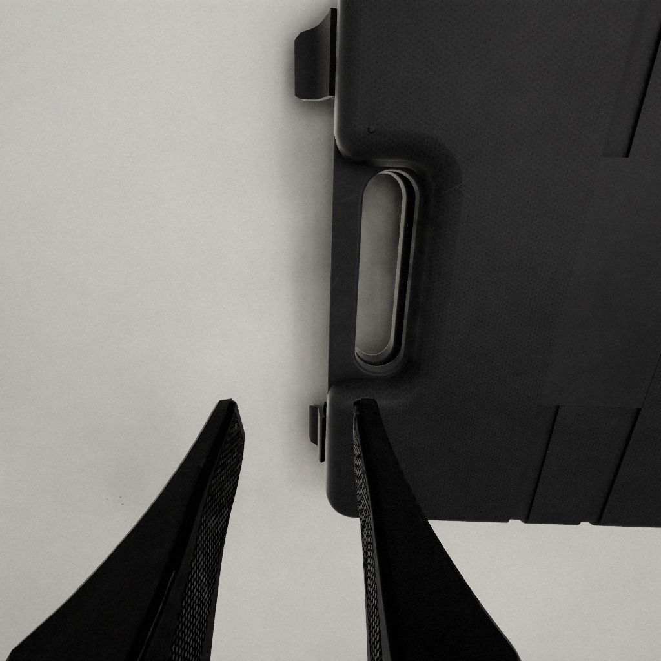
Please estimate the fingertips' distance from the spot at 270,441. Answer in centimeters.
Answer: 14.3 cm
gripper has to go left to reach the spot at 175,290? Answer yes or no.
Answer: yes
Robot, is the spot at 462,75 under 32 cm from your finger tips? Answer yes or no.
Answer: yes
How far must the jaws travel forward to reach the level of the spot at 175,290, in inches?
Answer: 4.2 in
